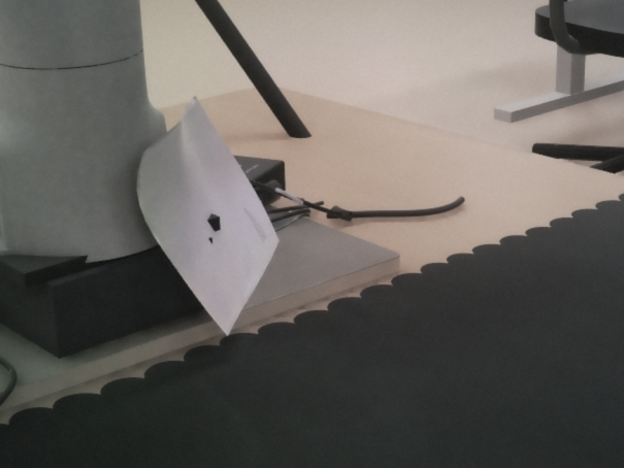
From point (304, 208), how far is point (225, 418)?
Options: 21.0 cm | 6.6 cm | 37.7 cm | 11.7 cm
37.7 cm
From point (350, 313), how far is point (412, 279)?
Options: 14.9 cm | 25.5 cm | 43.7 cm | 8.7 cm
8.7 cm
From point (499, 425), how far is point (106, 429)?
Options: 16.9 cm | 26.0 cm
26.0 cm
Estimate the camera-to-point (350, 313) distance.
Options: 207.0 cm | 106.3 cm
106.3 cm
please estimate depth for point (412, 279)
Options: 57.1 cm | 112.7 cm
112.7 cm
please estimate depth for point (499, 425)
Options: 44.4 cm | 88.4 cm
88.4 cm
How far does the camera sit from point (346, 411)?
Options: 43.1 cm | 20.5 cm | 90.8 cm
90.8 cm
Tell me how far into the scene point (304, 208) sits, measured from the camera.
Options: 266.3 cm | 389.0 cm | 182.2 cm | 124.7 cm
124.7 cm
